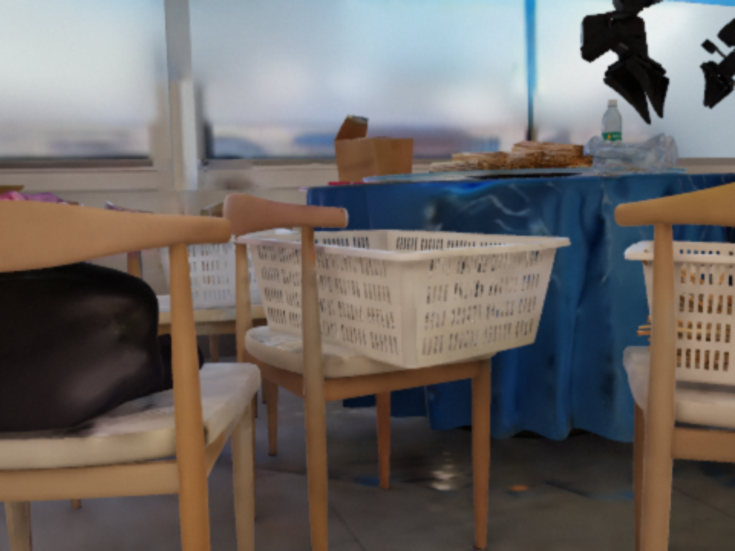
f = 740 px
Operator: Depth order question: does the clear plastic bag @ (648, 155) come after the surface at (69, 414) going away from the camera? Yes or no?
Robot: yes
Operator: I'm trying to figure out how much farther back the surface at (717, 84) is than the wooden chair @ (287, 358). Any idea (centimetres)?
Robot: 81 cm
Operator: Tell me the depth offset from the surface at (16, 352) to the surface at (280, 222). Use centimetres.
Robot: 35 cm
